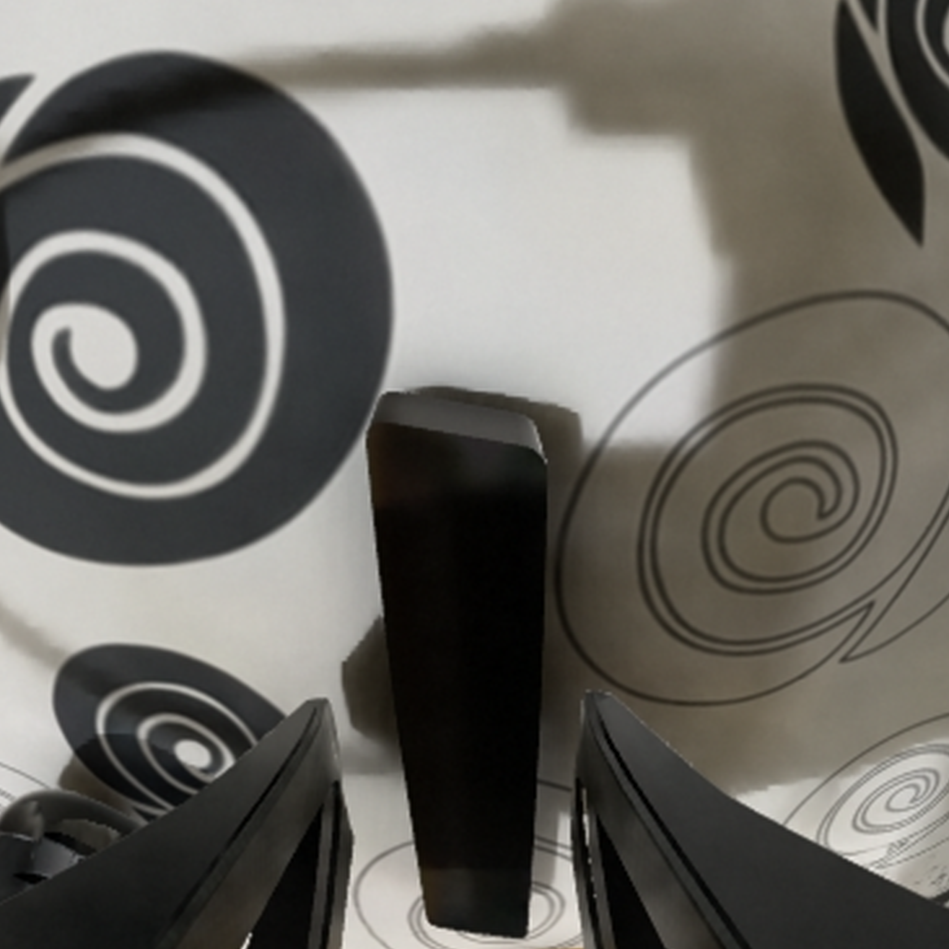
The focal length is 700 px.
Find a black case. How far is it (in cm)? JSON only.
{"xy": [447, 527], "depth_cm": 7.8}
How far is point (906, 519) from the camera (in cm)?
9.3
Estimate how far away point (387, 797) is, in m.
0.109
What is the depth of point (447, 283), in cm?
8.1
